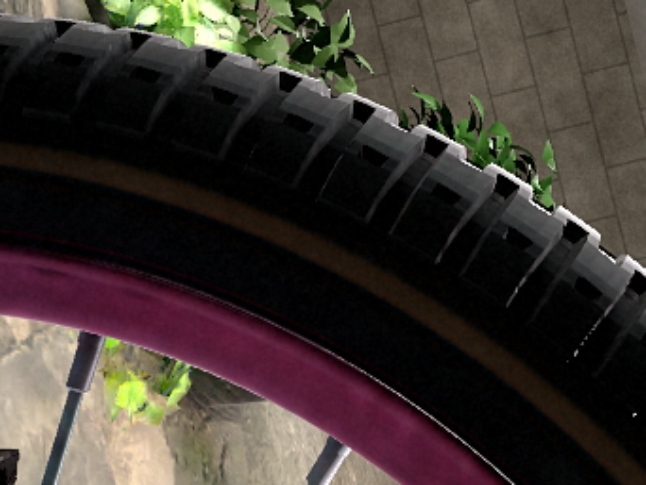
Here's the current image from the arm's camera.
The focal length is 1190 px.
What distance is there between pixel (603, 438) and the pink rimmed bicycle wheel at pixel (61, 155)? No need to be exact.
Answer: Between pixel (603, 438) and the pink rimmed bicycle wheel at pixel (61, 155), the distance is 10cm.
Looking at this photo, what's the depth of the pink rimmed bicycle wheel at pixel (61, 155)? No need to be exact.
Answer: The pink rimmed bicycle wheel at pixel (61, 155) lies at roughly 20cm from the camera.
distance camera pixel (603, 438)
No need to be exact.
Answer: The camera sees pixel (603, 438) at a depth of 18cm.
